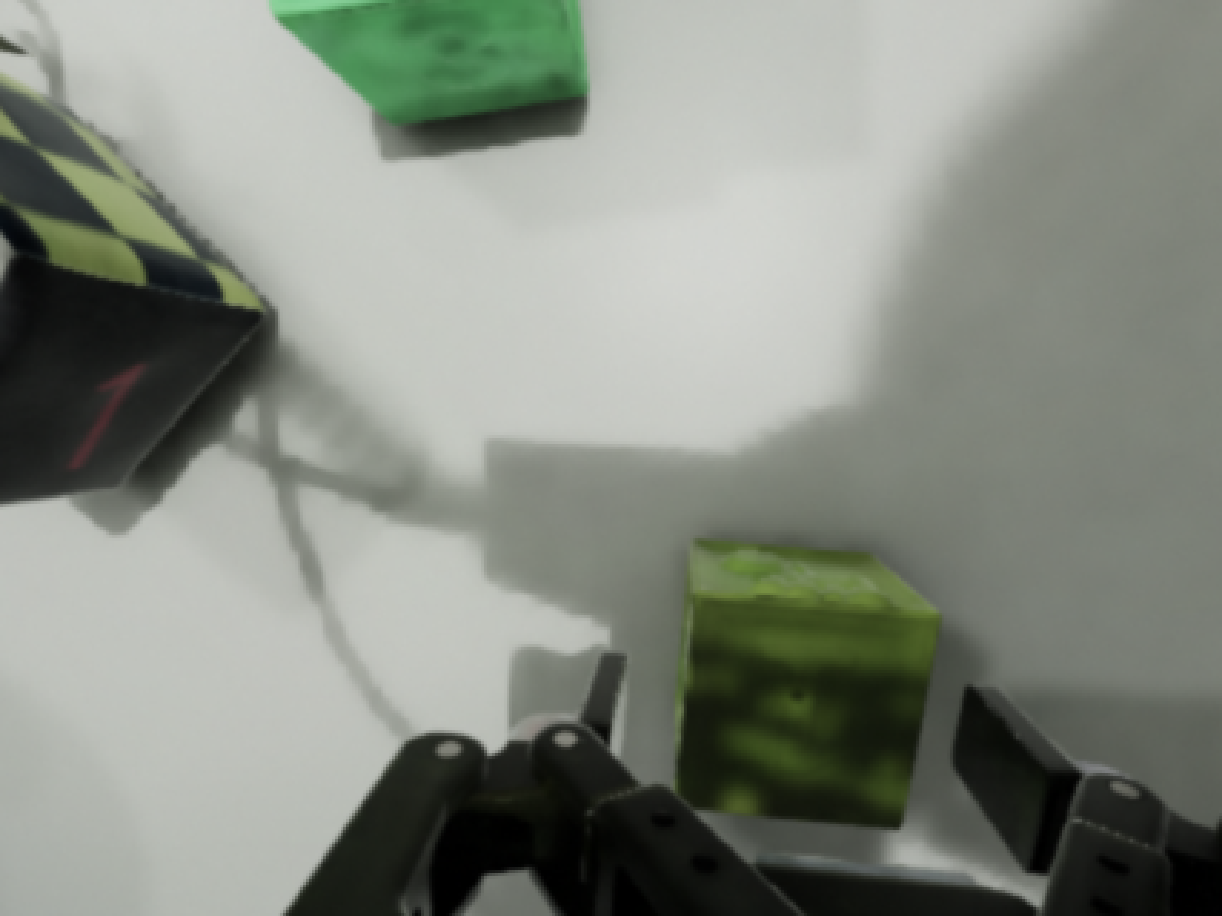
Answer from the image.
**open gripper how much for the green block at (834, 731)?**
6.3 centimeters.

